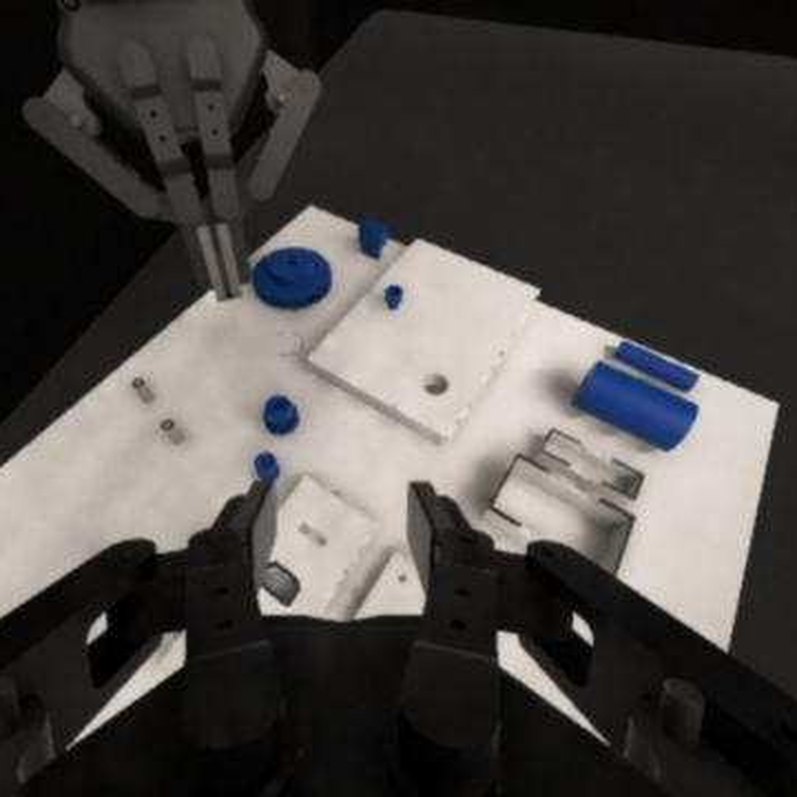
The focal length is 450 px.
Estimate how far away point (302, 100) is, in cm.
20.4
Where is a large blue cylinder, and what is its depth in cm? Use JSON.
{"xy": [656, 410], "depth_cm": 25.9}
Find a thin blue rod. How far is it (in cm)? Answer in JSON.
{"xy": [629, 350], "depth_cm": 30.4}
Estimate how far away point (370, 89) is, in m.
0.551
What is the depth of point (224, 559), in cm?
10.1
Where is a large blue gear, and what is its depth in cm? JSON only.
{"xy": [291, 277], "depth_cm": 33.5}
